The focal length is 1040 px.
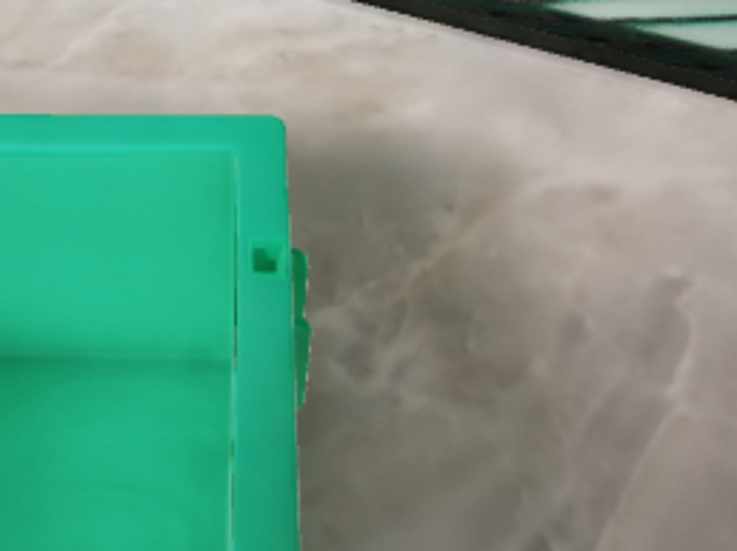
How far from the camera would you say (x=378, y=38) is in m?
0.327

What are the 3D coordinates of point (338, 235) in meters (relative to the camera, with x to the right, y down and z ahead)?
(-0.008, -0.011, 0.282)

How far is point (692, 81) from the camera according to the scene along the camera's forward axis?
0.343 meters

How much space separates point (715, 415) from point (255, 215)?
0.133 m

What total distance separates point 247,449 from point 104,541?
8.2 cm

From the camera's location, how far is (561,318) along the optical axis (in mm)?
273

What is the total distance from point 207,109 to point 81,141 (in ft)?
0.379

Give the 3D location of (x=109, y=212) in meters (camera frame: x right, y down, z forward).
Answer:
(-0.052, -0.013, 0.207)

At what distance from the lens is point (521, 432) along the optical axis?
0.836ft

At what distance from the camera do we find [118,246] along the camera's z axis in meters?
0.216

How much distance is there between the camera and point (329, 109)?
308mm

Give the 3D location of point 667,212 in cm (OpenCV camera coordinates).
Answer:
(8.0, -1.8, 29.6)

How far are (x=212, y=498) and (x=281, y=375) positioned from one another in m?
0.077

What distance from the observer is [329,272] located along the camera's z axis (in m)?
0.275

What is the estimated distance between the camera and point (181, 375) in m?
0.251

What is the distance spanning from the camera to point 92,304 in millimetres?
234
